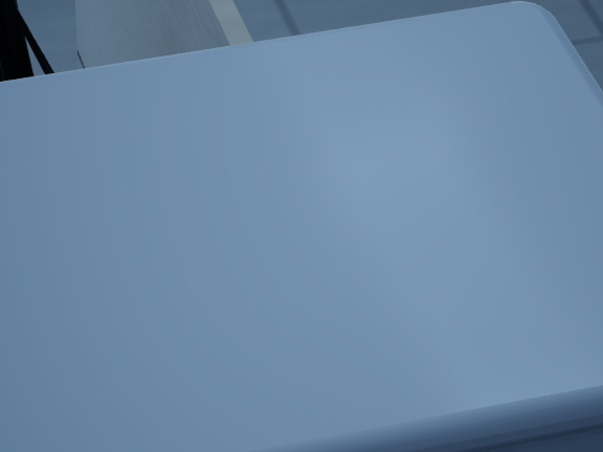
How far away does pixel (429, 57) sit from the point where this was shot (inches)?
28.1 inches
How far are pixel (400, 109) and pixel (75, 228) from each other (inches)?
3.3 inches
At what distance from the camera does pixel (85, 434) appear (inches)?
23.9 inches
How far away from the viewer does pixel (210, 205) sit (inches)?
26.3 inches
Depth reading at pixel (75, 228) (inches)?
26.0 inches
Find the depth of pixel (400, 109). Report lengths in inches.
27.4 inches
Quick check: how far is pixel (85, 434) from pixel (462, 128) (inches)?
5.1 inches
